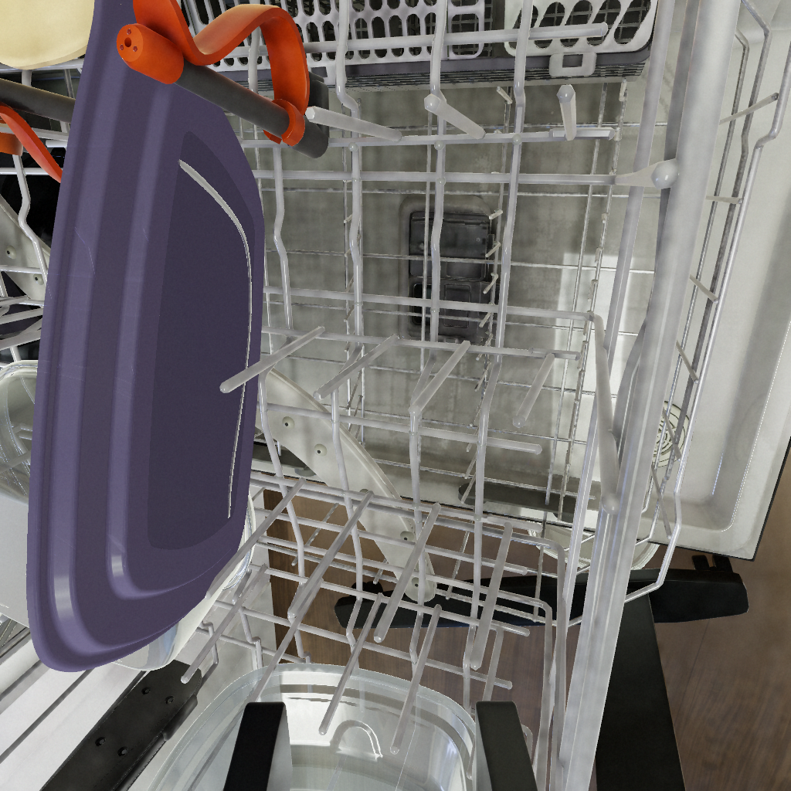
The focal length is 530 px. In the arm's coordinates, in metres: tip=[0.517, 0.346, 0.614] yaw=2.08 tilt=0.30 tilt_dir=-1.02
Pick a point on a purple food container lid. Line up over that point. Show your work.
Purple food container lid: at (176, 193)
Spot straight below the gripper: (538, 279)
Offset right in the image ~ -0.097 m
Offset up in the image ~ 0.097 m
Image right, in the arm's axes = (cos(yaw), sin(yaw)) = (cos(2.08), sin(2.08)) = (-0.487, 0.873)
Image up, in the arm's axes = (-sin(yaw), cos(yaw)) = (-0.873, -0.487)
Move = offset right * image right + offset up * image up = -0.097 * (-0.487, 0.873) + 0.097 * (-0.873, -0.487) = (-0.037, -0.132) m
Goal = tip + move = (0.517, 0.346) + (-0.037, -0.132) = (0.480, 0.214) m
Distance to move = sqrt((-0.037)**2 + (-0.132)**2) = 0.137 m
Lined up before the move (within 0.02 m)? 0.137 >= 0.02, so no
